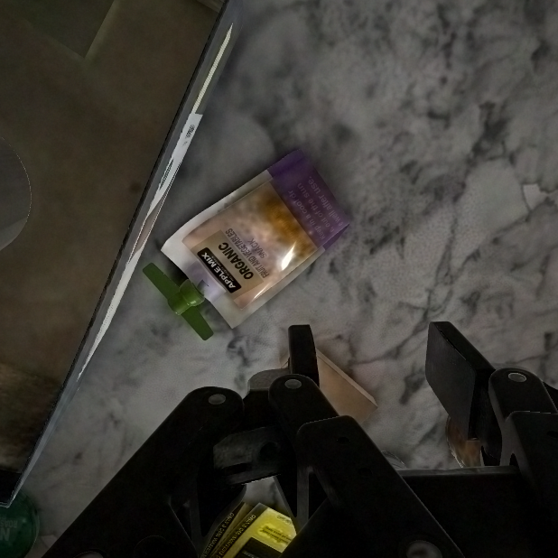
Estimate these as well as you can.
> how far away is the spot at pixel x=117, y=350 from the camera in this shot
A rough figure will do.
Close to 14 inches.
> Is the spot at pixel x=94, y=2 in front of the spot at pixel x=120, y=325, as seen from the camera? Return a boolean.
True
> need distance the spot at pixel x=132, y=163 to the spot at pixel x=94, y=2
A rough figure will do.
About 4 inches.
> depth from camera for the spot at pixel x=509, y=513
A rough figure will do.
About 3 inches from the camera.
> please estimate depth for the spot at pixel x=428, y=165
A rough figure will do.
That's 13 inches.
> Estimate how far the spot at pixel x=509, y=513 lies from the spot at pixel x=428, y=165 in the physical scene. A rough figure will do.
The distance is about 11 inches.
> How far is the spot at pixel x=132, y=163 from where the picture was taken? A rough figure will do.
12 inches, roughly.
> Can you measure the spot at pixel x=227, y=277 to the spot at pixel x=120, y=325? A rough figure will do.
approx 3 inches
